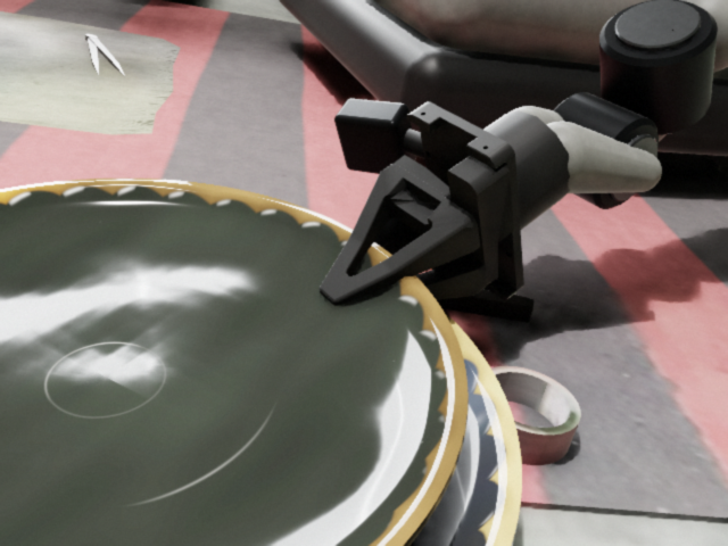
[request] Please identify which of pixel (x=163, y=174) and the small ring at (x=564, y=416) is nearest the camera. Format: JSON
[reply] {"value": "small ring at (x=564, y=416)"}
[request] Please identify which of pixel (x=644, y=32) and pixel (x=65, y=294) is nearest the camera. Format: JSON
[reply] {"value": "pixel (x=65, y=294)"}
[request] Please identify which of pixel (x=259, y=461) and pixel (x=640, y=98) is nearest the camera. Format: JSON
[reply] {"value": "pixel (x=259, y=461)"}
[request] Where along the depth axis is pixel (x=419, y=440), counting from the camera? I need it in cm. Format: JSON
[reply] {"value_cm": 29.6}
[request] Determine whether pixel (x=191, y=408) is positioned at a distance of less than 60 centimetres from the camera. Format: JSON
[reply] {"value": true}
[request] How far does pixel (x=259, y=461) sit from the small ring at (x=564, y=416)? I need it in cm. Format: JSON
[reply] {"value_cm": 16.2}
